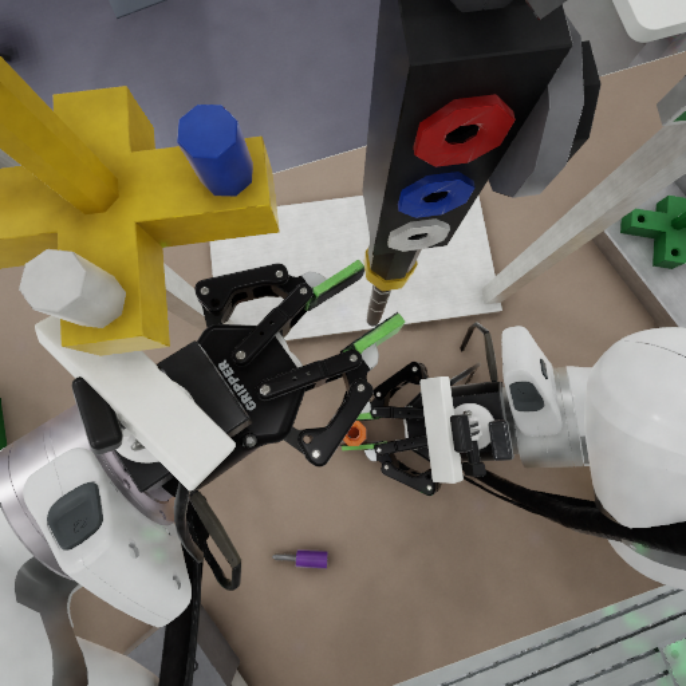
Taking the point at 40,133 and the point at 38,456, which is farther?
the point at 38,456

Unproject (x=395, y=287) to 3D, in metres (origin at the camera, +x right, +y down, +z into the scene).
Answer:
(0.029, -0.031, 0.238)

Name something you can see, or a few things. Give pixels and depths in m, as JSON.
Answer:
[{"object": "purple cylinder", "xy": [308, 562], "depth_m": 0.460}]

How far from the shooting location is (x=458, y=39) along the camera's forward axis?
0.270 ft

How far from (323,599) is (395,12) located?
51.8 cm

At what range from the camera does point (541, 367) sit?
0.358 m

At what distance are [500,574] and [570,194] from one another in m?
0.466

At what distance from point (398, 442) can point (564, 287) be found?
0.952 ft

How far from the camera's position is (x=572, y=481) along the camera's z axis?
19.32 inches

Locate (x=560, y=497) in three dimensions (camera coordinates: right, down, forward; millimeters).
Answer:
(180, 128, 354)

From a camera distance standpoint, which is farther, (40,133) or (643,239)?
(643,239)

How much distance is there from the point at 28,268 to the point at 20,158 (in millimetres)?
26

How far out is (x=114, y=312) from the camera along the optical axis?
0.405ft

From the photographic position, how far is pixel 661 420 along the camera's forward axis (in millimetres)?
218

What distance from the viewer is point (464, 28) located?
0.083 m

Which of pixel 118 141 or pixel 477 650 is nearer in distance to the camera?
pixel 118 141

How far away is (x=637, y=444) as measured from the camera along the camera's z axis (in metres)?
0.228

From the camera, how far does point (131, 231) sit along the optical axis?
0.132 m
